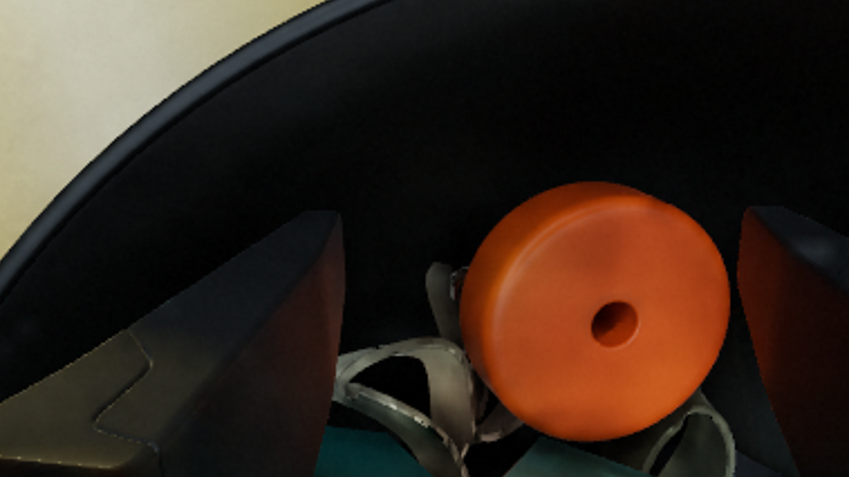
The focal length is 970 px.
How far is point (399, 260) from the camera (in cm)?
14.3
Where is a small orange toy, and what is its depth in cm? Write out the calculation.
Position in the image: (623, 294)
Endpoints: (501, 401), (688, 215)
Span in pixels = √((688 − 501)² + (401 − 215)²) = 264 px
Physical span ≈ 3.6 cm
Distance = focal length × physical span ÷ span in pixels = 970 × 3.6 ÷ 264 = 13.2 cm
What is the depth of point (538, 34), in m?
0.11
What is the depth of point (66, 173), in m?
0.15
